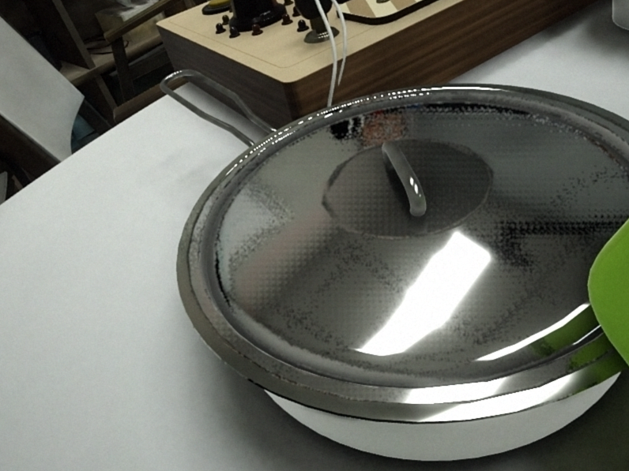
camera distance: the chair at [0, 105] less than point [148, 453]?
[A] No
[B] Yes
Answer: [A]
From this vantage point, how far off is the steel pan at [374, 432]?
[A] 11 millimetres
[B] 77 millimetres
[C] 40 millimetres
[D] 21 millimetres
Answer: [B]
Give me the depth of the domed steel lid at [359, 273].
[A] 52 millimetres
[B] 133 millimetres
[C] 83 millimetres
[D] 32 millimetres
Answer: [C]
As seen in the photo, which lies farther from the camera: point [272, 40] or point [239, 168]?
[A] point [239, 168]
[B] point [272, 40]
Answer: [B]
